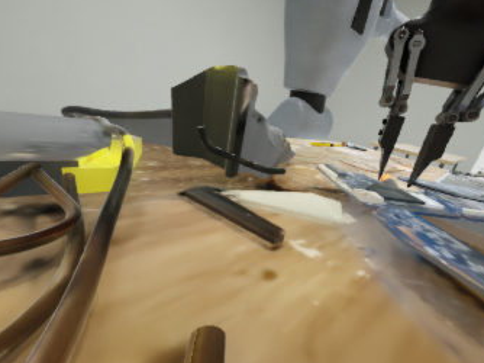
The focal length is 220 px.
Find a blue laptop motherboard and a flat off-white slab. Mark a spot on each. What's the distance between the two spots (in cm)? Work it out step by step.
Blue laptop motherboard: pixel (390, 211), depth ~ 13.2 cm
Flat off-white slab: pixel (315, 209), depth ~ 15.1 cm
Offset across the image ~ 4.1 cm
Depth offset = 15.1 - 13.2 = 1.9 cm
Total distance = sqrt(offset across the image**2 + depth offset**2) = sqrt(4.1**2 + 1.9**2) = 4.5 cm
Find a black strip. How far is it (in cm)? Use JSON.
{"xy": [252, 221], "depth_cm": 11.6}
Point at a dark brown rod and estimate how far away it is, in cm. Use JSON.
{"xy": [202, 355], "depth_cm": 4.8}
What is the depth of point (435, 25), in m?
0.165
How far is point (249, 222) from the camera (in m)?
0.115
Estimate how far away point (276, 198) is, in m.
0.157
